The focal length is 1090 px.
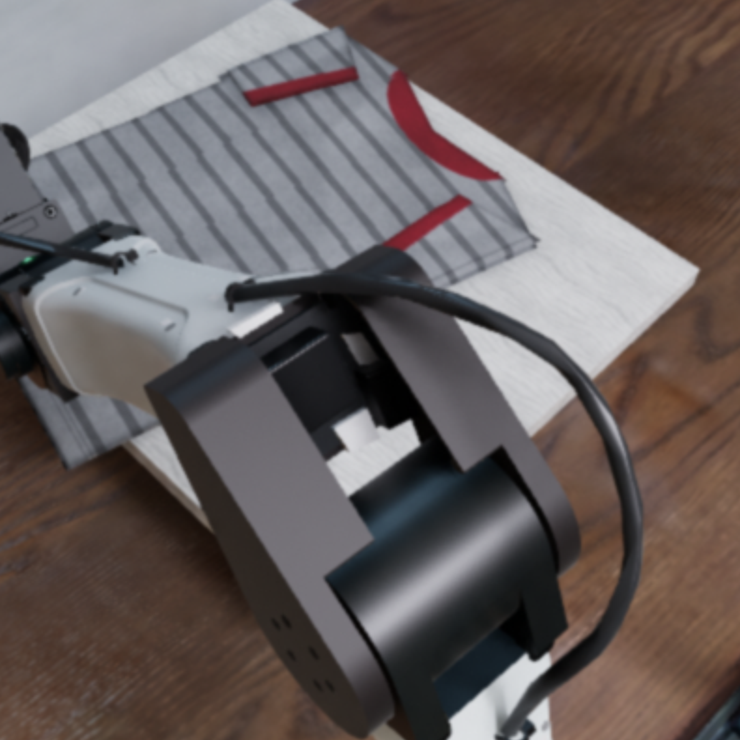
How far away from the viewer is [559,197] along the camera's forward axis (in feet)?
2.851

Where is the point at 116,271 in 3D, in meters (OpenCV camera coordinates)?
(-0.102, -0.039, 0.435)

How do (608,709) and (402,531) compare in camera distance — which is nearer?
(402,531)

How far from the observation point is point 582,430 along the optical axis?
845 millimetres

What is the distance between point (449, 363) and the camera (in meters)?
0.336

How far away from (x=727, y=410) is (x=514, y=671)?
56.2 centimetres

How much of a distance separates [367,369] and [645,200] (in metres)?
0.704

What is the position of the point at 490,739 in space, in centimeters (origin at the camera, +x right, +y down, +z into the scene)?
(3.9, 12.2, 36.1)

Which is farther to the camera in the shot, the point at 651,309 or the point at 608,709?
the point at 651,309

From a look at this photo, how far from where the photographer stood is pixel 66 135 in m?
0.880

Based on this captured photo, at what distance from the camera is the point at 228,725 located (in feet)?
2.283

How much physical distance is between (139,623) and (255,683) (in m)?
0.090

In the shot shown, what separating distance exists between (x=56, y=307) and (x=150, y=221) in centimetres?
38.6

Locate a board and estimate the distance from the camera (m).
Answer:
(595, 262), 0.830 m

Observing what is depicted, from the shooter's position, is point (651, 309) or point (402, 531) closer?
point (402, 531)

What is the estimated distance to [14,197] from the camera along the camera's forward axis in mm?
537

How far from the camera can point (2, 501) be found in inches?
30.68

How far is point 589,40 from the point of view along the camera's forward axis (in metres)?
1.130
